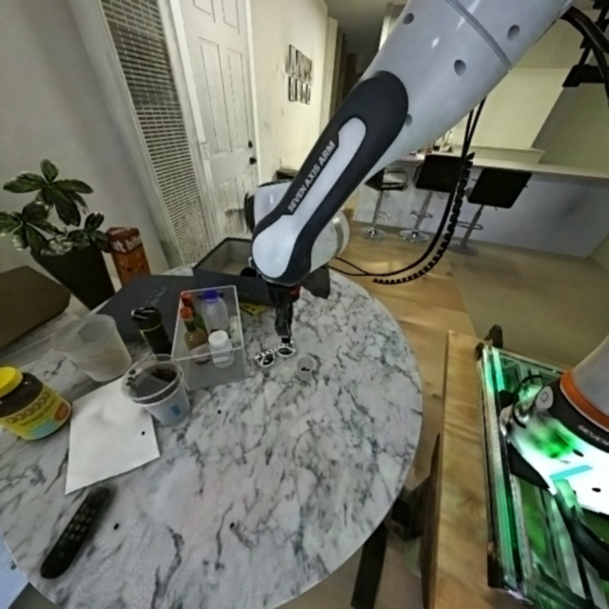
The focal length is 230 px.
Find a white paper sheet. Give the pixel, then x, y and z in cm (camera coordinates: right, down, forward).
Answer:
[91, 437], at (-44.2, 27.6, 48.4)

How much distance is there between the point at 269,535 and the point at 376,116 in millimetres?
594

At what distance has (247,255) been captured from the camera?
40.43 inches

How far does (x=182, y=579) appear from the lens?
350 mm

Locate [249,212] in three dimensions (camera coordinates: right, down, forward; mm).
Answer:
(-412, -691, 1752)

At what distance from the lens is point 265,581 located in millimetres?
353

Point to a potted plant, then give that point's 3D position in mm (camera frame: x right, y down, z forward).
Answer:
(86, 284), at (-806, -72, 859)

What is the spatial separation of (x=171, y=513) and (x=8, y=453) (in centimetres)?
36.4

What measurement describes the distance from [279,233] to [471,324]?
6.975 ft

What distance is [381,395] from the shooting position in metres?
0.60

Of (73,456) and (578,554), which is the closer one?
(578,554)

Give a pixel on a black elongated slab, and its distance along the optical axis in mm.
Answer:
(66, 558), 349 mm

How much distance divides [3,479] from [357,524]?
0.65m

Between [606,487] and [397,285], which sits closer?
[606,487]

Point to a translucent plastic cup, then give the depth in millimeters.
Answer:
(108, 358), 550 millimeters

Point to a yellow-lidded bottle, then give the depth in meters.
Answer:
[20, 408], 0.421 meters

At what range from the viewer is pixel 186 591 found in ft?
1.12

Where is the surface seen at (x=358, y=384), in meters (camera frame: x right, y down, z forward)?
(0.142, 0.213, 0.617)

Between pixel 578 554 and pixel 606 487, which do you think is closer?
pixel 578 554

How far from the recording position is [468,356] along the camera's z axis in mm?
634

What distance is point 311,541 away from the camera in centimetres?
38.8

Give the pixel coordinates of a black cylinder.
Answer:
(151, 316)

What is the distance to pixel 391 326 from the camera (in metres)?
0.79
